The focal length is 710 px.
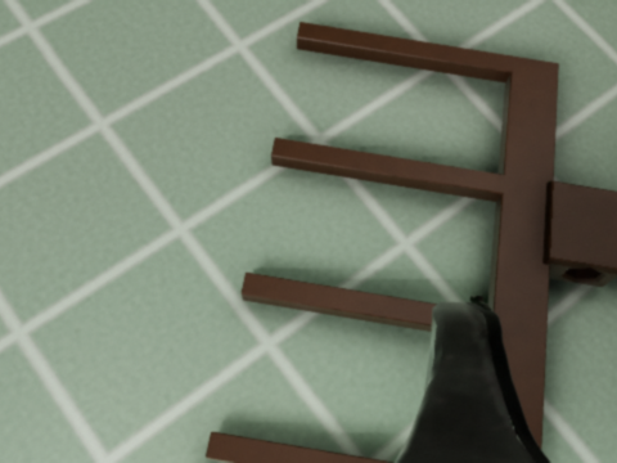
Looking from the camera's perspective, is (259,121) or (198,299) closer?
(198,299)

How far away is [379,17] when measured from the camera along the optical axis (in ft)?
0.730

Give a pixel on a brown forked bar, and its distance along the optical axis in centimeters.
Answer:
(548, 226), 18.6 centimeters

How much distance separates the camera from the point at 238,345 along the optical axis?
182 mm

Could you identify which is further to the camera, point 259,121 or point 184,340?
point 259,121

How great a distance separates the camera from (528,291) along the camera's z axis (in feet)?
0.595

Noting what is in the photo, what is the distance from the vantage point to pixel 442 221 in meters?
0.198

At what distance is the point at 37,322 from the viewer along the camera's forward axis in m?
0.181

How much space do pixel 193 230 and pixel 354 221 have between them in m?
0.044

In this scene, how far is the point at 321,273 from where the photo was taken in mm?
190

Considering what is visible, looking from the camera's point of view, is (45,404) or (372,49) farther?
(372,49)

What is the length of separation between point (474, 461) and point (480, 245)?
5.21 inches

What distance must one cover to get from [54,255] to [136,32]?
0.072 meters

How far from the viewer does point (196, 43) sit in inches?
8.43

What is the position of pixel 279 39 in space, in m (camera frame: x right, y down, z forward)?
(-0.009, -0.059, 0.217)

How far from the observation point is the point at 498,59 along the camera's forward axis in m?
0.208

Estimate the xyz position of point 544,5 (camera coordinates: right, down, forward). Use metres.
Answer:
(0.077, -0.074, 0.229)

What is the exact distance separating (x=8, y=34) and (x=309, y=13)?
8.9cm
